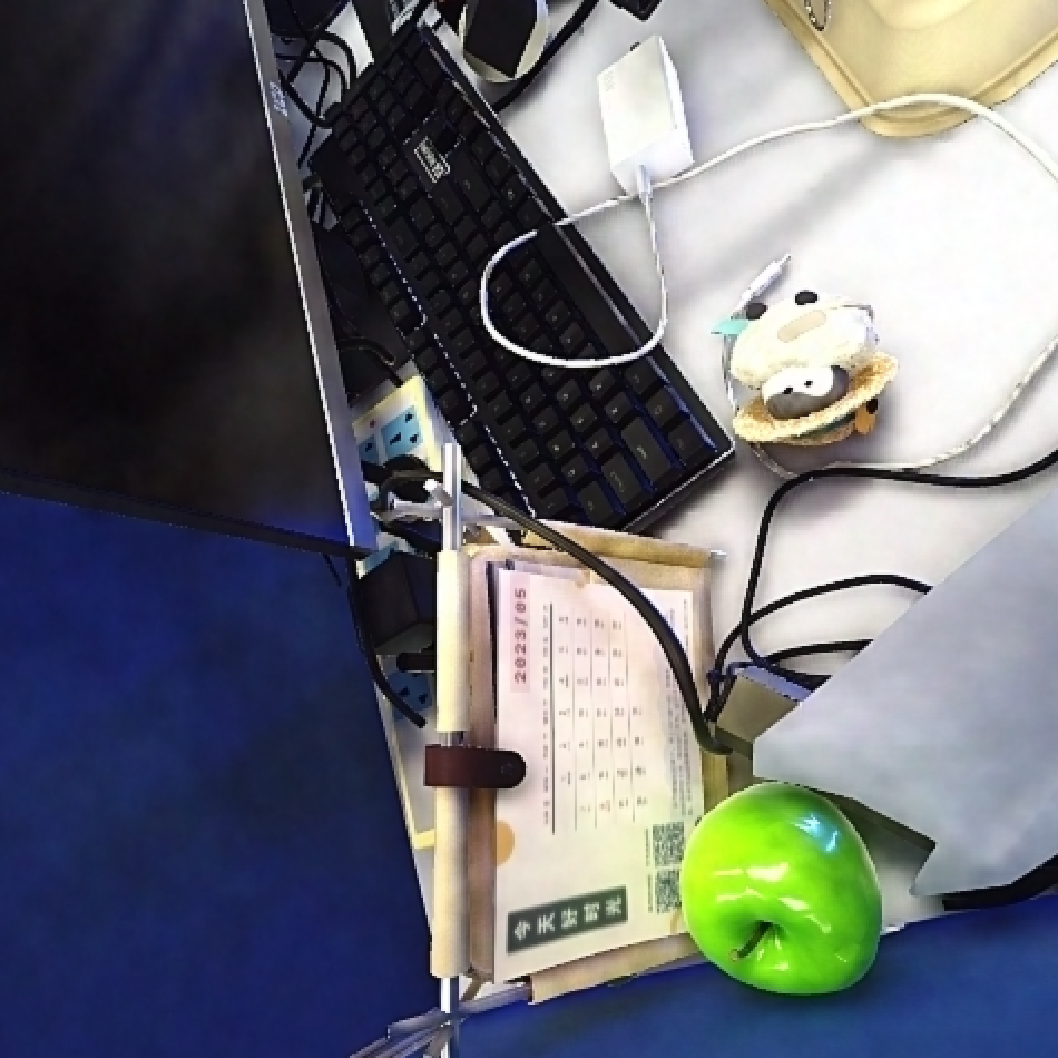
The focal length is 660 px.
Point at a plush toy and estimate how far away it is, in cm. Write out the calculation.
Pixel: (831, 377)
Edges: (791, 298), (827, 442)
Span in the image = √((827 − 791)² + (442 − 298)²) = 148 px
Real span ≈ 6.6 cm
Depth = focal length × real span ÷ span in the image = 660 × 6.6 ÷ 148 = 29.4 cm
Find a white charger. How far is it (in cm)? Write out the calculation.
Pixel: (633, 159)
Edges: (603, 127), (683, 113)
Span in the image = √((683 − 603)² + (127 − 113)²) = 81 px
Real span ≈ 4.7 cm
Depth = focal length × real span ÷ span in the image = 660 × 4.7 ÷ 81 = 38.3 cm
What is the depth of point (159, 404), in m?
0.247
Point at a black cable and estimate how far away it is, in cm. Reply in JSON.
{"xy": [662, 633], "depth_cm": 25.7}
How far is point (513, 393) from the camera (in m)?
0.401
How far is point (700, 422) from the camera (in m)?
0.354
